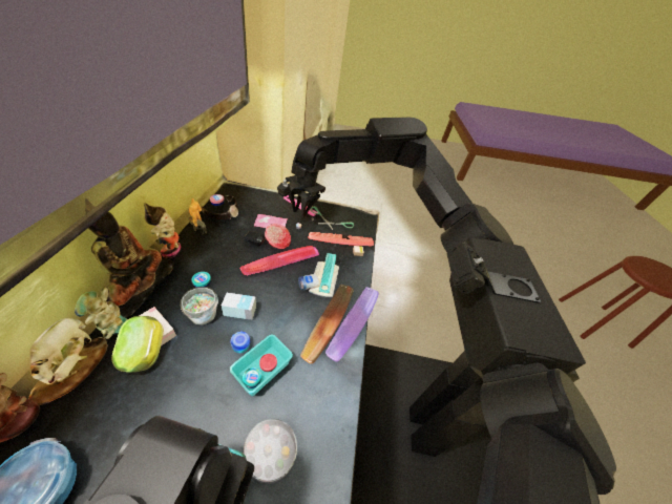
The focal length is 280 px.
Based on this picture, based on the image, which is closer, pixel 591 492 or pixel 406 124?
pixel 591 492

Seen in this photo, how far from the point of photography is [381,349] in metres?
1.286

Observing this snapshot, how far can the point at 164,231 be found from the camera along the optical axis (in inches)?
26.78

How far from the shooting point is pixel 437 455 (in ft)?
3.288

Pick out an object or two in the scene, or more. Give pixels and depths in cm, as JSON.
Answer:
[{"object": "white cow figurine", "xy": [67, 356], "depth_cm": 46.7}, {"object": "brown orange comb", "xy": [320, 336], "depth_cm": 63.5}, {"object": "purple comb", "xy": [350, 323], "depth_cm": 67.1}, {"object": "dark seated figurine", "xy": [133, 269], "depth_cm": 58.1}]

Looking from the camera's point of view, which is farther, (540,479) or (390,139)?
(390,139)

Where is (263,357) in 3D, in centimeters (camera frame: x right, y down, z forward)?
(-15.2, 21.4, 57.1)

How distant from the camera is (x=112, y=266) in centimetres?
56.3

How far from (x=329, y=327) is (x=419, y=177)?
1.553ft

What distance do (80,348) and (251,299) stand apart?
1.039 ft

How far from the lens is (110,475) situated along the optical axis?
197mm

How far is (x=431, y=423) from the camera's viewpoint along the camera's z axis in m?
0.914

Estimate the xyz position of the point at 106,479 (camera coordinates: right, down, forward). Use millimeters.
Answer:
(-168, 165, 194)

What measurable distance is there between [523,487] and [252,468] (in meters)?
0.279

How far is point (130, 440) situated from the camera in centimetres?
22.5

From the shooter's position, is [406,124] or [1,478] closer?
[1,478]

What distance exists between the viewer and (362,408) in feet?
3.579

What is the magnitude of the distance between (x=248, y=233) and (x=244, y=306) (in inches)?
10.68
